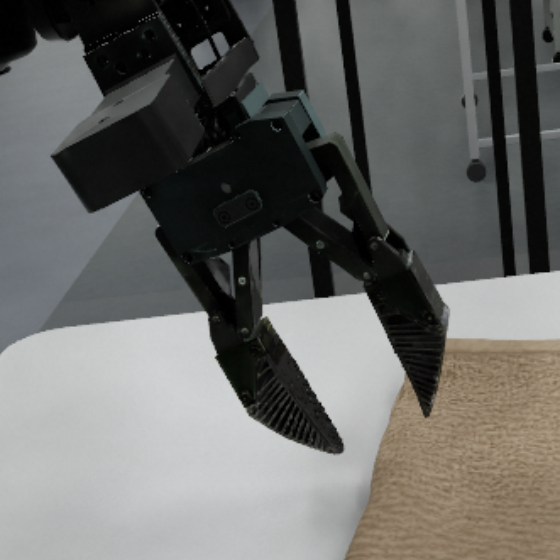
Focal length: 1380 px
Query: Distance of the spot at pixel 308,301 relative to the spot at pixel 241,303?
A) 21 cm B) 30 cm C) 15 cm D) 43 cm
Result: B) 30 cm
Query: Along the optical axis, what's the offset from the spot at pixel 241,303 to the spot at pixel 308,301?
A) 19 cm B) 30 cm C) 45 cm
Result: B) 30 cm
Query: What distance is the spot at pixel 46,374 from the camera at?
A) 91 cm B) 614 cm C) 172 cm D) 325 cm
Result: A) 91 cm
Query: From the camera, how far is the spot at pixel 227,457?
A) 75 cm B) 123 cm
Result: A) 75 cm
